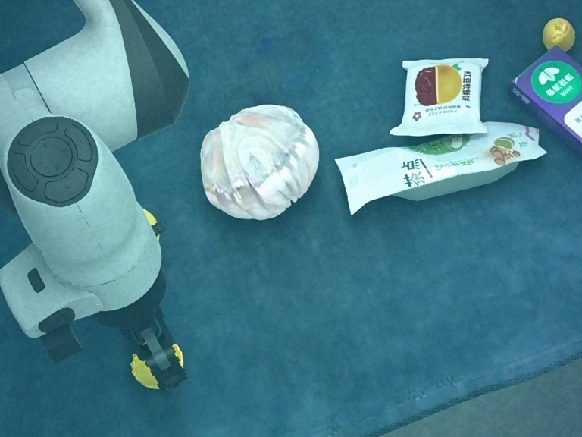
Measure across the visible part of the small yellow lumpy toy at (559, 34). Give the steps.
Actual size ~ 3.1 cm
Opposite edges: (542, 34), (575, 34)
Size in the image = 575 - 542 = 33 px
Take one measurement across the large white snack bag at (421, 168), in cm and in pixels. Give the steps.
Actual size ~ 18.5 cm
Opposite edges: (345, 187), (538, 140)
Size in the image = sqrt((538 - 345)**2 + (187 - 140)**2) = 199 px
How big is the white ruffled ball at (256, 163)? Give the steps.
Actual size ~ 11.2 cm
Opposite edges: (208, 199), (307, 126)
Size in the image = sqrt((307 - 208)**2 + (199 - 126)**2) = 123 px
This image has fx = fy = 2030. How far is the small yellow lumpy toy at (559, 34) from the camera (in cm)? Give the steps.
Depth = focal length * actual size / size in the image = 2030 * 3.1 / 33 = 190.7 cm
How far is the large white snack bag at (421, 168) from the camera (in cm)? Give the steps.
Depth = focal length * actual size / size in the image = 2030 * 18.5 / 199 = 188.7 cm
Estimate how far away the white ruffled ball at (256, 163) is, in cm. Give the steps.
Depth = focal length * actual size / size in the image = 2030 * 11.2 / 123 = 184.8 cm
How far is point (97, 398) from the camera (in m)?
1.844
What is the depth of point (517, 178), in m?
1.878
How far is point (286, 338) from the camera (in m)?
1.840
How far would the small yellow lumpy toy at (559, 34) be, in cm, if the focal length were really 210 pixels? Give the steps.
Depth = focal length * actual size / size in the image = 210 * 3.1 / 33 = 19.7 cm
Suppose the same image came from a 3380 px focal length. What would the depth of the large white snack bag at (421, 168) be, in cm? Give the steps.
Depth = focal length * actual size / size in the image = 3380 * 18.5 / 199 = 314.2 cm
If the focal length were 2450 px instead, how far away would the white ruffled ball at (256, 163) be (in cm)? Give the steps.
Depth = focal length * actual size / size in the image = 2450 * 11.2 / 123 = 223.1 cm
